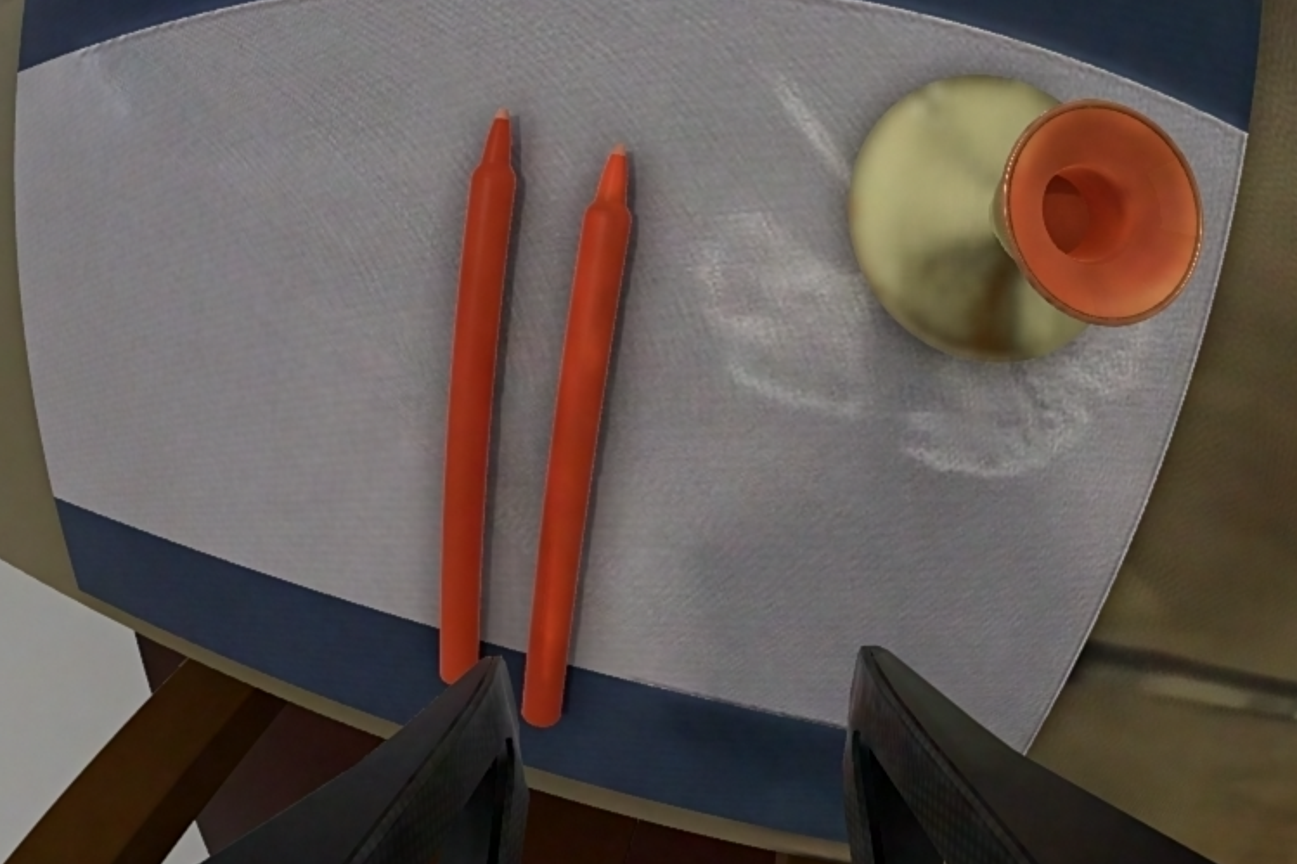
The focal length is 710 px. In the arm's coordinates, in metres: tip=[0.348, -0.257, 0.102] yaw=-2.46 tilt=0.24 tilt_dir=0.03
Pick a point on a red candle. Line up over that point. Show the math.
Red candle: at (615, 227)
Going straight down, the gripper lands at: (740, 477)
Error right in the image ~ -0.028 m
Error up in the image ~ 0.065 m
Image right, in the arm's axes = (cos(yaw), sin(yaw)) = (cos(-2.46), sin(-2.46)) = (-0.777, -0.630)
Image up, in the arm's axes = (-sin(yaw), cos(yaw)) = (0.630, -0.777)
Move = error right * image right + error up * image up = -0.028 * (-0.777, -0.630) + 0.065 * (0.630, -0.777) = (0.063, -0.033) m
Target = tip + move = (0.348, -0.257) + (0.063, -0.033) = (0.411, -0.290) m
Distance to move = sqrt(0.063**2 + (-0.033)**2) = 0.071 m
Already lined up (within 0.02 m)? 0.071 >= 0.02, so no
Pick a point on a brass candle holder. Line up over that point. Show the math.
Brass candle holder: at (982, 206)
Going straight down, the gripper lands at: (740, 477)
Error right in the image ~ 0.055 m
Error up in the image ~ 0.070 m
Image right, in the arm's axes = (cos(yaw), sin(yaw)) = (cos(-2.46), sin(-2.46)) = (-0.777, -0.630)
Image up, in the arm's axes = (-sin(yaw), cos(yaw)) = (0.630, -0.777)
Move = error right * image right + error up * image up = 0.055 * (-0.777, -0.630) + 0.070 * (0.630, -0.777) = (0.001, -0.089) m
Target = tip + move = (0.348, -0.257) + (0.001, -0.089) = (0.349, -0.346) m
Distance to move = sqrt(0.001**2 + (-0.089)**2) = 0.089 m
Already lined up (within 0.02 m)? 0.089 >= 0.02, so no
